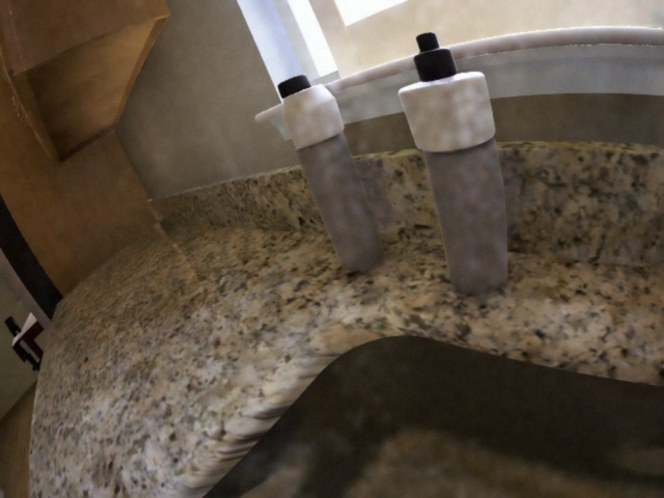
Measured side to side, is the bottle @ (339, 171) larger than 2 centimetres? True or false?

true

